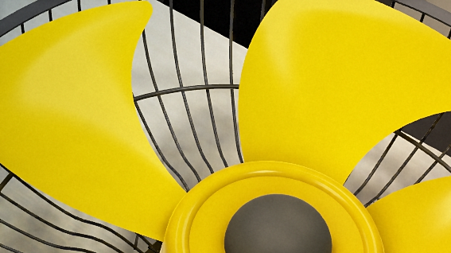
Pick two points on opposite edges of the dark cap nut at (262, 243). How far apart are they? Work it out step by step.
Real span ~ 3.6 cm
Endpoints: (224, 243), (331, 243)
Span in the image = 331 - 224 = 107 px
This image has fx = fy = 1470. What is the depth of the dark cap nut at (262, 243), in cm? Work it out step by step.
Depth = focal length * real span / span in the image = 1470 * 3.6 / 107 = 49.5 cm
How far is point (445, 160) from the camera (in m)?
0.71
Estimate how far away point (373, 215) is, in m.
0.52
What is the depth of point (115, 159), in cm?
53.1
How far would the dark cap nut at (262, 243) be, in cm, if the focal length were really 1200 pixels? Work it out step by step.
Depth = focal length * real span / span in the image = 1200 * 3.6 / 107 = 40.4 cm
